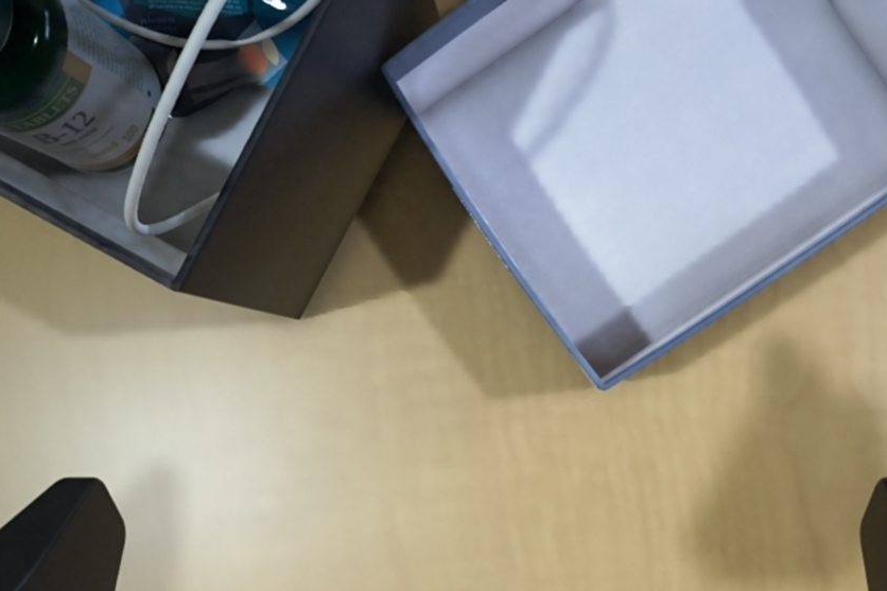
camera-to-white cable at (x=196, y=40) distance	18.7 centimetres.
camera-to-pixel (x=398, y=549) distance	34.3 centimetres.
L/R offset from the fingertips to the white cable at (x=196, y=40)	Left: 6.6 centimetres.
pixel (x=398, y=549) L-R distance from jaws	Left: 4.9 centimetres.
